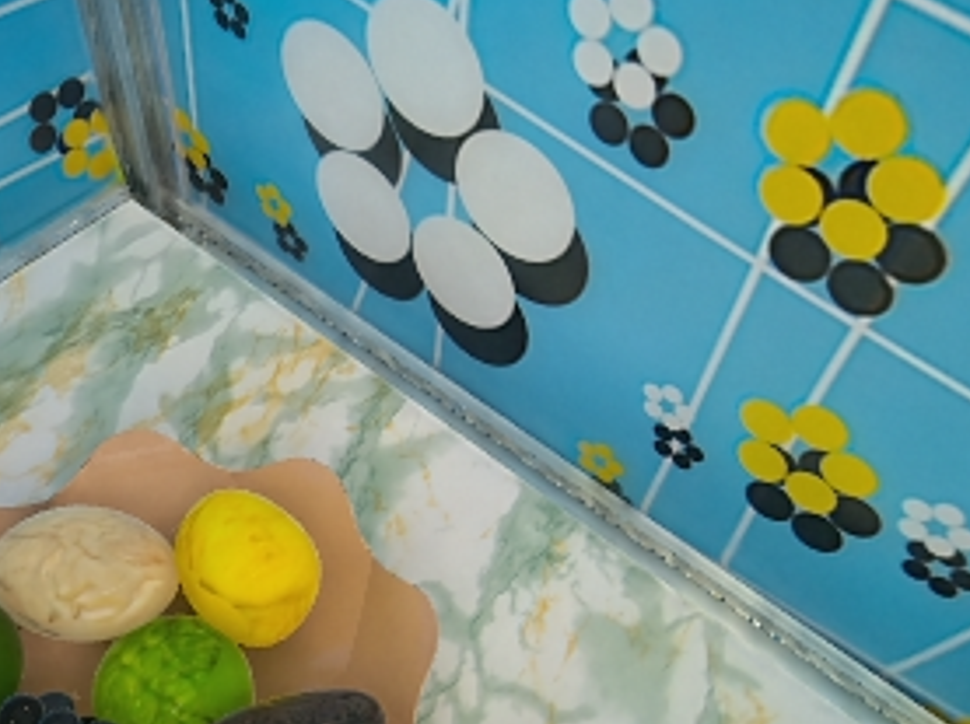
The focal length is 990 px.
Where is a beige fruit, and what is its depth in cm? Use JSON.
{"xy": [78, 554], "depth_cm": 42.9}
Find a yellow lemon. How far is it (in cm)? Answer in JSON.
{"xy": [257, 564], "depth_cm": 43.7}
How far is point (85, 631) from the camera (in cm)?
43.0
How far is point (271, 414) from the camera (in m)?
0.59
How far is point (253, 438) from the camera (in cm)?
57.9
